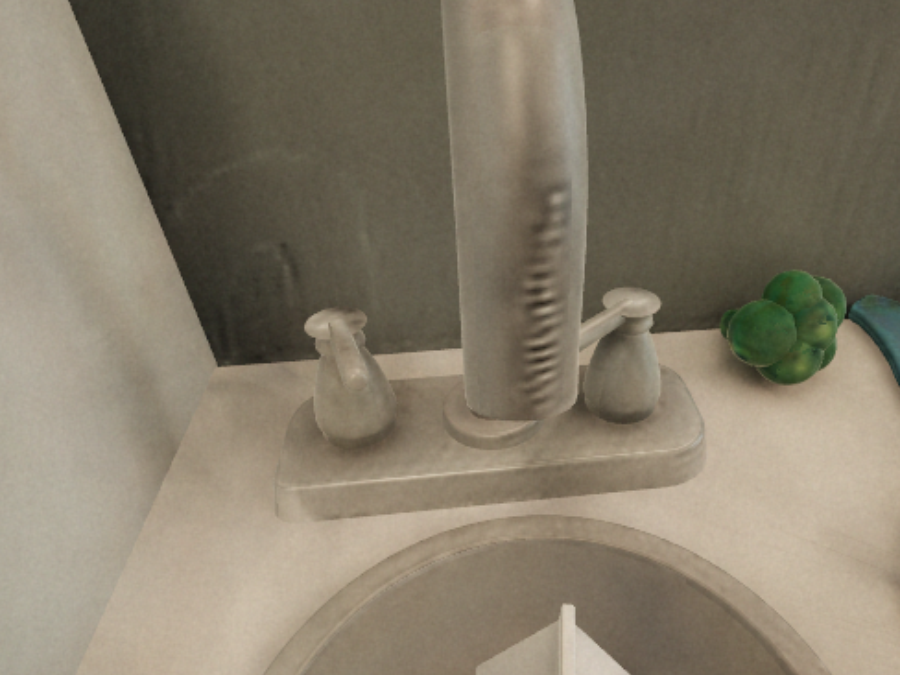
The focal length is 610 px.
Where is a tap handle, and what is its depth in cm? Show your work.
Position in the image: (624, 377)
Endpoints: (619, 287), (619, 423)
Size in the image = 423 - 287 = 136 px
Actual size ≈ 4.8 cm
Depth = focal length * actual size / size in the image = 610 * 4.8 / 136 = 21.5 cm
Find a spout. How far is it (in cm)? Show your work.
Position in the image: (502, 137)
Endpoints: (450, 154), (586, 146)
Size in the image = sqrt((586 - 450)^2 + (154 - 146)^2) = 136 px
Actual size ≈ 1.9 cm
Depth = focal length * actual size / size in the image = 610 * 1.9 / 136 = 8.5 cm
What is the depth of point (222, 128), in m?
0.216
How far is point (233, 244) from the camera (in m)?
0.242
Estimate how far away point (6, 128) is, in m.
0.155
